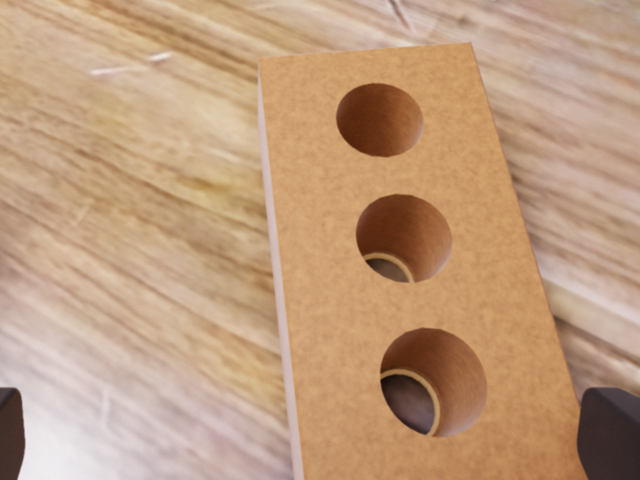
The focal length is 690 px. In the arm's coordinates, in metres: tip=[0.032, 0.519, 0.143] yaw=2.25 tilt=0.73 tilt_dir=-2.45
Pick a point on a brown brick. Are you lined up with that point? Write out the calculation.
Brown brick: pixel (435, 159)
Going straight down, the gripper lands at: (284, 466)
Offset right in the image ≈ 0.034 m
Offset up in the image ≈ 0.058 m
Image right, in the arm's axes = (cos(yaw), sin(yaw)) = (cos(2.25), sin(2.25)) = (-0.628, 0.778)
Image up, in the arm's axes = (-sin(yaw), cos(yaw)) = (-0.778, -0.628)
Move = offset right × image right + offset up × image up = 0.034 × (-0.628, 0.778) + 0.058 × (-0.778, -0.628) = (-0.066, -0.010) m
New position = tip + move = (0.032, 0.519) + (-0.066, -0.010) = (-0.034, 0.509) m
Distance to move = √((-0.066)² + (-0.010)²) = 0.067 m
Lined up (within 0.02 m)? 0.067 ≥ 0.02, so no
